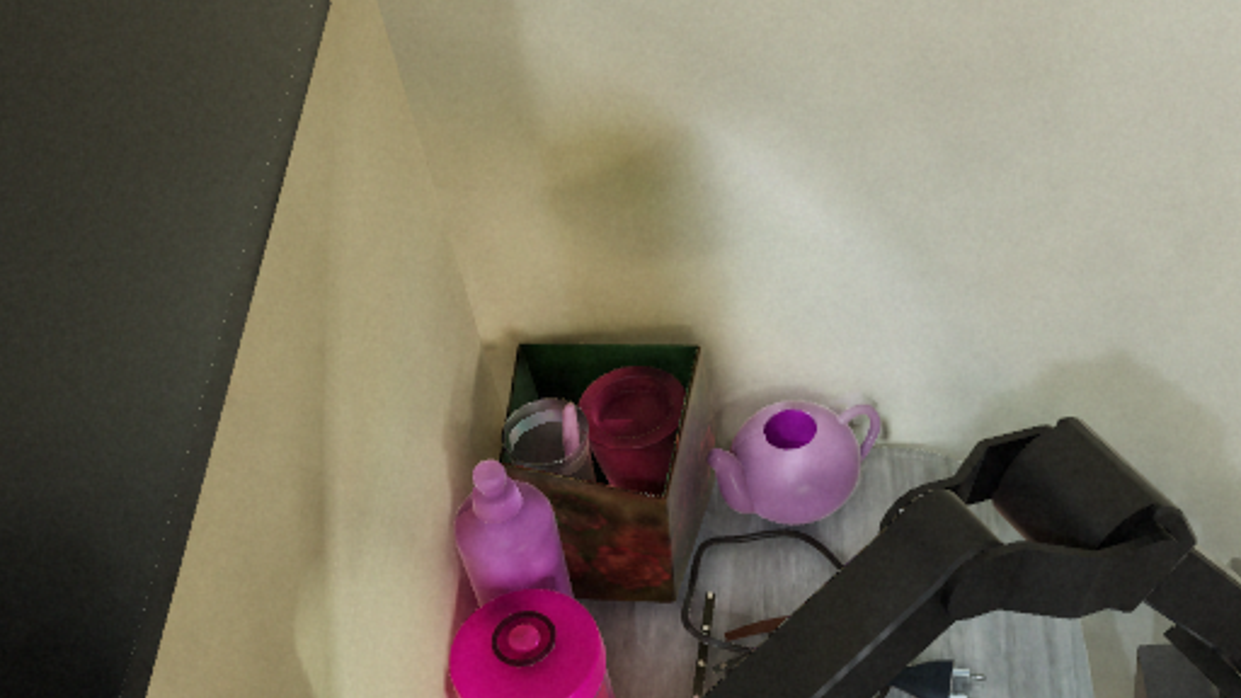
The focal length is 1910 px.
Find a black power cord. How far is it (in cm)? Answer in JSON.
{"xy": [914, 677], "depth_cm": 119.3}
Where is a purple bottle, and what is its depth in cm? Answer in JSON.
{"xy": [502, 556], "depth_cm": 114.8}
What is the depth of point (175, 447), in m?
0.539
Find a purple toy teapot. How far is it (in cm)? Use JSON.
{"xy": [769, 454], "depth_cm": 126.4}
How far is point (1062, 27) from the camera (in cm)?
107.8
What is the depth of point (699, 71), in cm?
110.4
